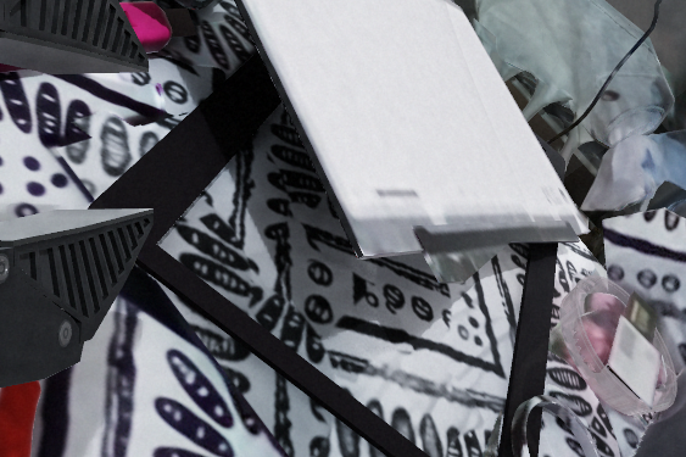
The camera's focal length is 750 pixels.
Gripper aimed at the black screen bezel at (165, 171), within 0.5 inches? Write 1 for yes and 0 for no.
0
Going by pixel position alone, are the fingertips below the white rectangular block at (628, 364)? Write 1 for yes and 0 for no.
0.
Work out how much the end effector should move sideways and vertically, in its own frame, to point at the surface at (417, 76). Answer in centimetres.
The sideways and vertical offset from the gripper's axis to the surface at (417, 76) is 7.9 centimetres right and 3.4 centimetres up.
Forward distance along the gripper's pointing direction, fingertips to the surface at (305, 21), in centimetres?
Approx. 10.8 centimetres.
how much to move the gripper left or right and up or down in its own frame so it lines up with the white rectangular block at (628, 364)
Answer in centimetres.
The gripper should go 20.0 centimetres right and 12.8 centimetres down.
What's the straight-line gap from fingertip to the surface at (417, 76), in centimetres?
approx 21.2 centimetres
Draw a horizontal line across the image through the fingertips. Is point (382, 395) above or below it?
In the image, point (382, 395) is below the fingertips.
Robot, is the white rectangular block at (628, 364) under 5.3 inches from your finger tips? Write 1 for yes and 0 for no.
0
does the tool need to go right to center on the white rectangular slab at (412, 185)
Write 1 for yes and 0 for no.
1
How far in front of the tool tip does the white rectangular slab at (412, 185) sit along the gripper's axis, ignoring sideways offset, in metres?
About 0.111 metres along the axis.
